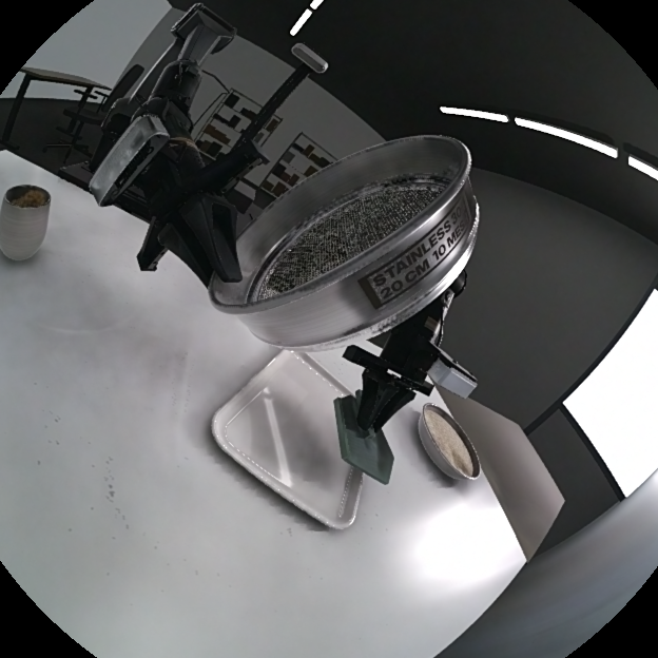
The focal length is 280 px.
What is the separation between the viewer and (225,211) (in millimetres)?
217

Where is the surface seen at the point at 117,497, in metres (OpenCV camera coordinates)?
(-0.163, 0.129, 0.143)

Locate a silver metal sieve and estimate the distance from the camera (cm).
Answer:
(424, 250), 11.3 cm

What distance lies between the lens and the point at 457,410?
0.861 metres

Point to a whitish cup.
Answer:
(31, 233)

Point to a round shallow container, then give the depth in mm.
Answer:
(436, 437), 530 mm

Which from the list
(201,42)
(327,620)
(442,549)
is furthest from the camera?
(442,549)

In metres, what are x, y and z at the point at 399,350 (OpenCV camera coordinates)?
(0.085, 0.026, 0.329)

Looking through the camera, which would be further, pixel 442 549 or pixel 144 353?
pixel 442 549

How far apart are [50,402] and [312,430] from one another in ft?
1.012

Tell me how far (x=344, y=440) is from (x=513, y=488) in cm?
80.8

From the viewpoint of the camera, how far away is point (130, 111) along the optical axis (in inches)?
13.21

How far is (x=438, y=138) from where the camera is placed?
0.159 meters

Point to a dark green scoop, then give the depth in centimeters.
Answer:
[353,450], 30.9 centimeters

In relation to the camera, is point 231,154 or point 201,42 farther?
point 201,42

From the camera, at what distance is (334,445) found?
0.359m

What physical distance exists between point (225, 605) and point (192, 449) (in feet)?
0.483

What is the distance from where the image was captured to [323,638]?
5.34 inches

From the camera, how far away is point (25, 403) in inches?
4.92

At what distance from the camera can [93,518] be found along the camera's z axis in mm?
116

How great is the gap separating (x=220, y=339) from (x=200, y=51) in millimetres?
422
